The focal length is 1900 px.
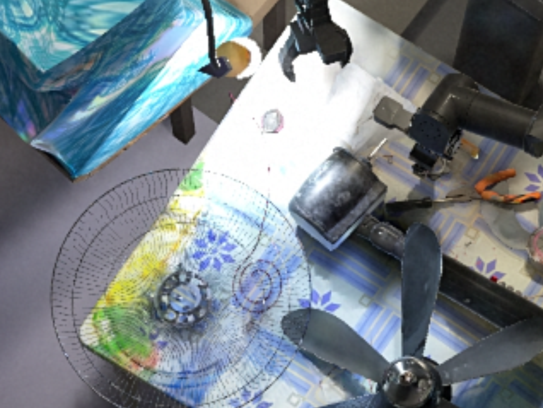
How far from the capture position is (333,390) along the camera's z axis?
3.716m

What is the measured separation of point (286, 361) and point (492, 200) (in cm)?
53.5

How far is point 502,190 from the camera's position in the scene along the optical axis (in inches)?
150.49

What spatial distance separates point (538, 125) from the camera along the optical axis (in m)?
3.333

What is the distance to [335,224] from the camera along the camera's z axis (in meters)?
3.710

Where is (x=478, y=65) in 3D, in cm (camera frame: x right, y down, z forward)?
(45.9, -30.6, 420.3)

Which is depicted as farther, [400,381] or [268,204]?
[268,204]

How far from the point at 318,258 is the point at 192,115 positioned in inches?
32.38

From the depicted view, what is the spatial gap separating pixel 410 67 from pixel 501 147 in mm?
251

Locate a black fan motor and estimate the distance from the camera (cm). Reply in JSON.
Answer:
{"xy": [325, 212], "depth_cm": 369.6}

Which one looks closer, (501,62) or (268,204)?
(268,204)

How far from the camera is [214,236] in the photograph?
149.87 inches

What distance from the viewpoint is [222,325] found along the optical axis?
3.754 meters

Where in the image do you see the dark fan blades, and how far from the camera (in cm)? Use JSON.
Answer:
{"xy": [414, 398], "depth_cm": 353.3}

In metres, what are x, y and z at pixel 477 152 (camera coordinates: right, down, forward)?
(0.415, -0.104, 3.834)

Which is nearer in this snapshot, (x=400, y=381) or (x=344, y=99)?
(x=400, y=381)

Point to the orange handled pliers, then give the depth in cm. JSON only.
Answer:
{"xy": [465, 197], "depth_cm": 381.6}

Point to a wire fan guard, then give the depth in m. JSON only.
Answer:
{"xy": [176, 279], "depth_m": 3.759}

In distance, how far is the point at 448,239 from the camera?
3802 mm

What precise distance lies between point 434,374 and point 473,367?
7.6cm

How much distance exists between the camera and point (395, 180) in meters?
3.839
